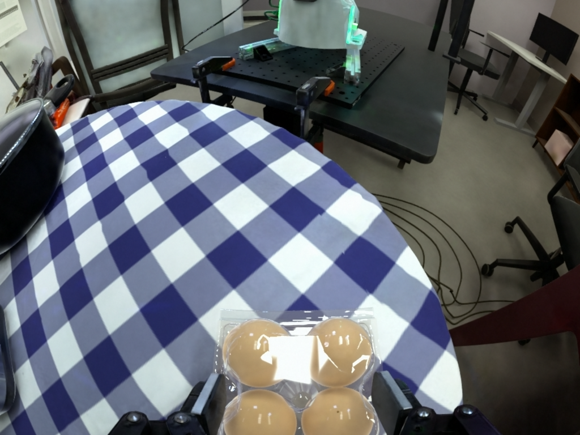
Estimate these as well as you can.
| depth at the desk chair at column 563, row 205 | 25.7 inches |
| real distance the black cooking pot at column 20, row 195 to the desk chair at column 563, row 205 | 59.7 inches |
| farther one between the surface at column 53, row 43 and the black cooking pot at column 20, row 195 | the surface at column 53, row 43 |
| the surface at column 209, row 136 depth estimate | 13.0 inches |
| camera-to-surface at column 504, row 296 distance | 36.3 inches |
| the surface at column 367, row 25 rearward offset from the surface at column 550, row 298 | 14.0 inches |
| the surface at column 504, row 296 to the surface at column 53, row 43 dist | 108.5 inches |
